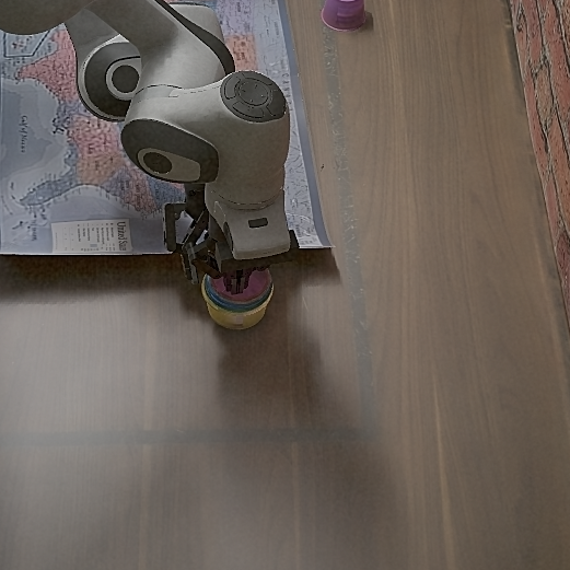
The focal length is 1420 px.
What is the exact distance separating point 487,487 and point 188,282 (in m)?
0.46

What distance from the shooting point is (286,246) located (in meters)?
1.57

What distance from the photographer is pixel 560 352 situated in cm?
177.1

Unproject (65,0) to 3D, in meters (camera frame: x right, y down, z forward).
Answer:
(-0.215, -0.278, 1.390)

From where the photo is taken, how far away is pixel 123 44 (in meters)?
1.67

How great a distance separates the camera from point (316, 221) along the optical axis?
6.148ft

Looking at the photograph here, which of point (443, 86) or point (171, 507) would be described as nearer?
point (171, 507)

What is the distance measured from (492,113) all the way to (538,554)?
688 millimetres

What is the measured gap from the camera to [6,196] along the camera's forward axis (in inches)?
74.18

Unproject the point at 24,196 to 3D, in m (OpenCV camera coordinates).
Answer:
(-0.345, -0.117, 1.886)

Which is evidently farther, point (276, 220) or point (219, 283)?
point (219, 283)

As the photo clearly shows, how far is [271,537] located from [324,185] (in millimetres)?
533

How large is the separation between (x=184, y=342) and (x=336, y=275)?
0.22m

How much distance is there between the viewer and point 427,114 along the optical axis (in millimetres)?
2012

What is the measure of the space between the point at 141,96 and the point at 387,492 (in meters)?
0.53

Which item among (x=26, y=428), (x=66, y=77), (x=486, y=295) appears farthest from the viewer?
(x=66, y=77)

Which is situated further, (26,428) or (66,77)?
(66,77)

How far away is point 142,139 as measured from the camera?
4.914 ft

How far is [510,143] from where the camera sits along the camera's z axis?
1.98 metres

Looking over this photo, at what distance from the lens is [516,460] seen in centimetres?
167.4

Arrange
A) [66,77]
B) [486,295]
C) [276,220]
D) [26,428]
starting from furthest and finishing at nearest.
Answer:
[66,77] → [486,295] → [26,428] → [276,220]

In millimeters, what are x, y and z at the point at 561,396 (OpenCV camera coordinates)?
(336, 136, 1731)

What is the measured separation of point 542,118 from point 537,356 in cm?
34.2
